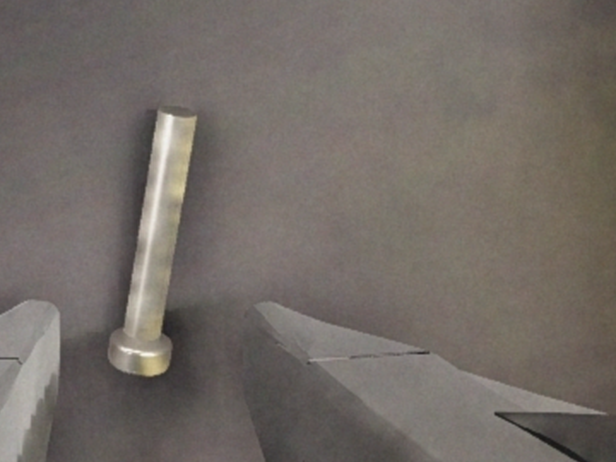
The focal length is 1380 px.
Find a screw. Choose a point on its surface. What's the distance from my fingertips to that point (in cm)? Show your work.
Where the fingertips would meet: pixel (153, 329), depth ≈ 13.7 cm
Screw: pixel (151, 346), depth ≈ 14.7 cm
Forward = object depth - fingertip depth = 14.7 - 13.7 = 1.0 cm
Right of the fingertips ≈ 0.0 cm
Down from the fingertips ≈ 0.3 cm
Straight-line distance = √(forward² + right² + down²) = √(1.0² + 0.0² + 0.3²) = 1.0 cm
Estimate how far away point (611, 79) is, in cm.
14.3
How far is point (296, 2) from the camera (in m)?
0.14
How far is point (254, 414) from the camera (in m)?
0.14
